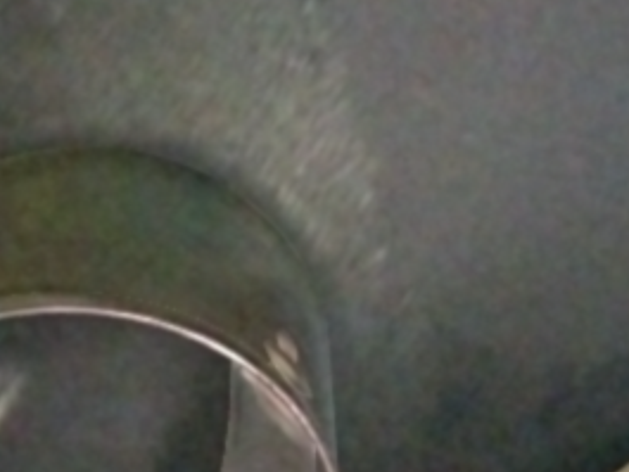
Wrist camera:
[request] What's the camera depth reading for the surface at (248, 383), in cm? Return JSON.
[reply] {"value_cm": 20.1}
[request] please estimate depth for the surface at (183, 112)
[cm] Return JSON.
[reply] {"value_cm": 22.5}
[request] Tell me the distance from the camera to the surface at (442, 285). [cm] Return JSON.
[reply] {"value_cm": 23.7}
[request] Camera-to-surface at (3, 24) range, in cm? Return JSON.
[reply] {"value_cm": 21.9}
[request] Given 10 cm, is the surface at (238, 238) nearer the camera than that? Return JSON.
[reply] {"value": false}
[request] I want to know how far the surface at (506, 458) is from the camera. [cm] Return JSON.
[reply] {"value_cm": 24.9}
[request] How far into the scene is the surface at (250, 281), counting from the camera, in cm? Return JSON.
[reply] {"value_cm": 21.6}
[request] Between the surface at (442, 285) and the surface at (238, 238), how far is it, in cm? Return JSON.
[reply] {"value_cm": 2.7}
